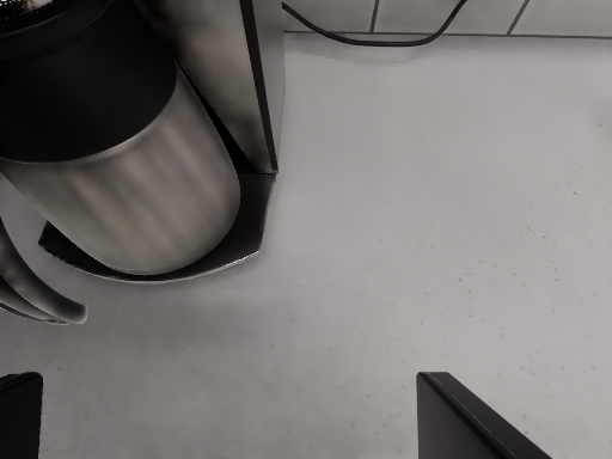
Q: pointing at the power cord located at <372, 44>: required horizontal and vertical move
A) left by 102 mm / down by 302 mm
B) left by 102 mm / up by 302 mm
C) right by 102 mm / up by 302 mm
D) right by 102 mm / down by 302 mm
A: C
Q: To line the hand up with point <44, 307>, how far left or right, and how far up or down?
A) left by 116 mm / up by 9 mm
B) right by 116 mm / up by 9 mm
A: A
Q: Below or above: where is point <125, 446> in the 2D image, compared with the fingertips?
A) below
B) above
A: A
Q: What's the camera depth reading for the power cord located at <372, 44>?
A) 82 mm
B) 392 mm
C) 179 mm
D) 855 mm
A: B
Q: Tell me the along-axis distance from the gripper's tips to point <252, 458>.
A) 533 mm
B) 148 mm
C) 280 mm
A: B
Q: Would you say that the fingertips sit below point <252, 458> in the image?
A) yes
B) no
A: B
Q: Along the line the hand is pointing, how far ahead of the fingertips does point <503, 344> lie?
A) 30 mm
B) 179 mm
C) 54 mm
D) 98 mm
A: B
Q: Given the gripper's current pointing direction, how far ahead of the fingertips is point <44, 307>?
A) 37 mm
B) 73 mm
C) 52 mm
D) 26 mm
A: B
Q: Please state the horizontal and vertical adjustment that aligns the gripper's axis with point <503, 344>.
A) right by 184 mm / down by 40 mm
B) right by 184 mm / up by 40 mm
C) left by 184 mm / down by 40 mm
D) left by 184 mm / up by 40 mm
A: A
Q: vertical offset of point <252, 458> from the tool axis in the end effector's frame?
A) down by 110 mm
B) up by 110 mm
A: A
